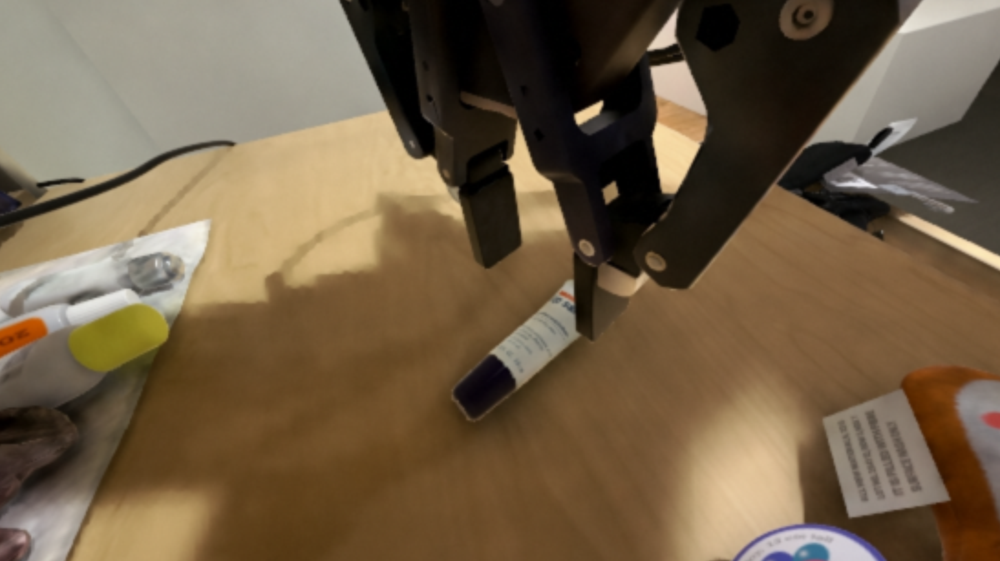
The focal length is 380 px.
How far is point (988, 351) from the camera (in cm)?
15.5
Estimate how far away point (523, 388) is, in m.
0.16
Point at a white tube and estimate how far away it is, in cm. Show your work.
Pixel: (532, 340)
Endpoints: (530, 318), (561, 352)
Size in pixels = √((561 − 530)² + (352 − 318)²) = 46 px
Actual size ≈ 2.0 cm
Distance = focal length × actual size / size in pixels = 380 × 2.0 / 46 = 16.5 cm
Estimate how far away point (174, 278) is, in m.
0.23
